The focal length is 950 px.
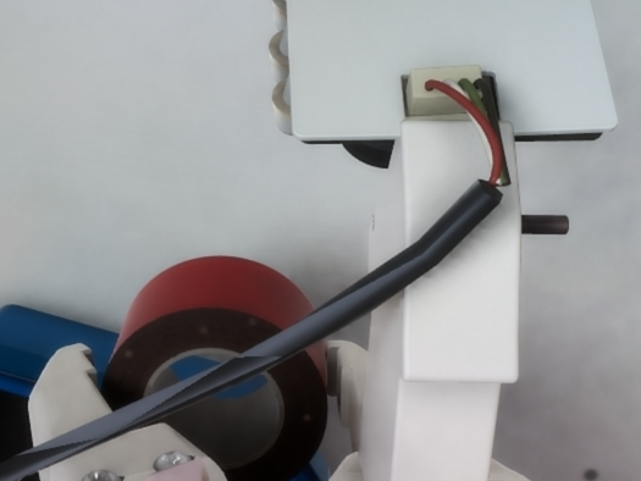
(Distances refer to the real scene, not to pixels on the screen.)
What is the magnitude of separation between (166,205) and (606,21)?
0.420ft

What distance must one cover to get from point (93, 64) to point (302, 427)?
0.13 m

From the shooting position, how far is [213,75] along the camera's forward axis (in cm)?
25.7

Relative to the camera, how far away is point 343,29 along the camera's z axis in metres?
0.10

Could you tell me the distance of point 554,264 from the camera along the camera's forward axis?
0.896 feet

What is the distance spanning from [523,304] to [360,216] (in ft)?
0.18

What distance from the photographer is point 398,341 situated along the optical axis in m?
0.09

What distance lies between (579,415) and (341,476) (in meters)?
0.18

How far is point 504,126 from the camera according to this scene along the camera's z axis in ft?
0.31

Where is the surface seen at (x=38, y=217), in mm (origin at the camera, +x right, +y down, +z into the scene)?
(-82, -7, 271)

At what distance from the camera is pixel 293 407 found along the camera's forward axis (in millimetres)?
183

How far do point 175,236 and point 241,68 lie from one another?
52 mm

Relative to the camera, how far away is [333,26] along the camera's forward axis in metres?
0.10

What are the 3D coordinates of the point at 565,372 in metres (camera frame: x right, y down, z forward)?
(0.072, 0.039, 0.284)

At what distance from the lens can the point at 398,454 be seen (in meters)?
0.10

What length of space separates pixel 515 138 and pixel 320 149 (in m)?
0.17

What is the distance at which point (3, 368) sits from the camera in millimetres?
227

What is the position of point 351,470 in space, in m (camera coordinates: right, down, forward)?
(0.004, 0.030, 0.124)
